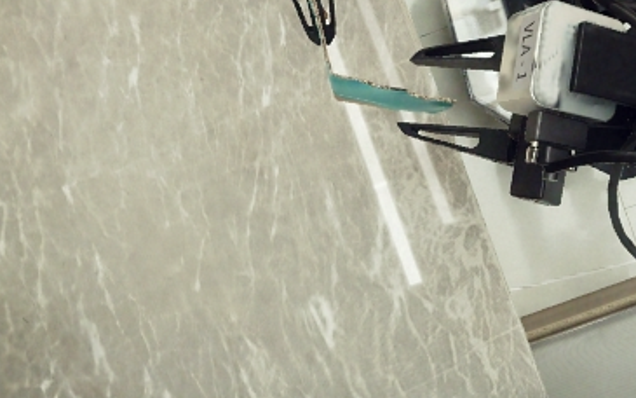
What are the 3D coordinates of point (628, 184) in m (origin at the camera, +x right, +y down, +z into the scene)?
(0.660, -0.031, 1.291)

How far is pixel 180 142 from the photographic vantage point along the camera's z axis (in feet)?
1.572

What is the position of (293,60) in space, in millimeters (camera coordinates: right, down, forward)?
(-18, -105, 470)

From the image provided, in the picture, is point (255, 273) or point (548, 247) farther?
point (548, 247)

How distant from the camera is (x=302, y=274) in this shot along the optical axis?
47.7 cm

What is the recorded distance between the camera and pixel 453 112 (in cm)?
131.1

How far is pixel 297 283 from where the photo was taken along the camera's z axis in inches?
18.82

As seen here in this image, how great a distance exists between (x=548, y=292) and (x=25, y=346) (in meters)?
1.093

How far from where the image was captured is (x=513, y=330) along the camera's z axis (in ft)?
1.535

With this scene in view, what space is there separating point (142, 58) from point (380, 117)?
187 mm

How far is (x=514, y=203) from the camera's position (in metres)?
1.311

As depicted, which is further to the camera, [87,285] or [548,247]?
[548,247]

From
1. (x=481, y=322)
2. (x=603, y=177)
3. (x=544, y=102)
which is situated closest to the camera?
(x=544, y=102)

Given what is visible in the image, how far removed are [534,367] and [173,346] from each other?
0.907 ft

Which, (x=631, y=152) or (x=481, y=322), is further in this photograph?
(x=481, y=322)

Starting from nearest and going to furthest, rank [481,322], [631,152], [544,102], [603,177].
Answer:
[631,152] → [544,102] → [481,322] → [603,177]

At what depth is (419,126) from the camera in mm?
359

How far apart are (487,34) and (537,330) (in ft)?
1.895

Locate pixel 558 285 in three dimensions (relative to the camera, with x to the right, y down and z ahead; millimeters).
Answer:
(515, 185, 1312)

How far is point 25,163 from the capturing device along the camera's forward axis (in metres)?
0.489

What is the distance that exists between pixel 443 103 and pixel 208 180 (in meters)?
0.201

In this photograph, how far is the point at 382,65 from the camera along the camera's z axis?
0.465m

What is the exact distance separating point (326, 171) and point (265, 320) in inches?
4.83
